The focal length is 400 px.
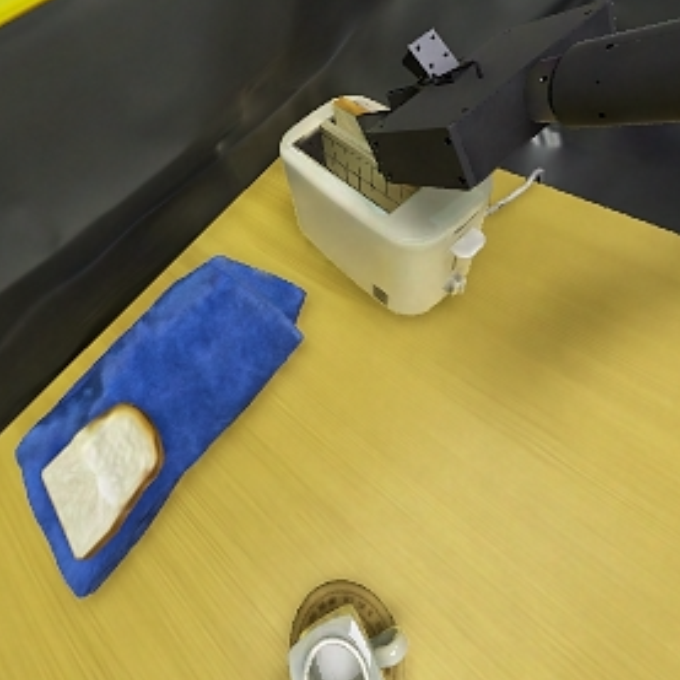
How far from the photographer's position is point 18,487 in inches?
18.90

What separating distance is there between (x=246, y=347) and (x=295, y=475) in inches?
5.83

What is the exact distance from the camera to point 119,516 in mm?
417

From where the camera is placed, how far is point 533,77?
0.743 feet

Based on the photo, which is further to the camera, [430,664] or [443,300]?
[443,300]

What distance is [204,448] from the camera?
0.464m

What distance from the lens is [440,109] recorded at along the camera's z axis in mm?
239

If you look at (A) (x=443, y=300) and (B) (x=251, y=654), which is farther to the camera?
(A) (x=443, y=300)

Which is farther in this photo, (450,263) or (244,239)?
(244,239)

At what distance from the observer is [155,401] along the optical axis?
46.9cm

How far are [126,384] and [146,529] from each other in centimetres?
15.3

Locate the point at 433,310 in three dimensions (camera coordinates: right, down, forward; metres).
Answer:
(0.108, -0.049, 0.518)

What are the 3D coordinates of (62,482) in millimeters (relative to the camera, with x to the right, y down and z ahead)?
(-298, 140, 430)

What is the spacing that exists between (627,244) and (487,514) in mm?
366

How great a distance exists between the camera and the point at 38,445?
18.07 inches

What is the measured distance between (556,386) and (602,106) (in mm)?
331

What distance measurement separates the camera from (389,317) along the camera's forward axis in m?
0.519
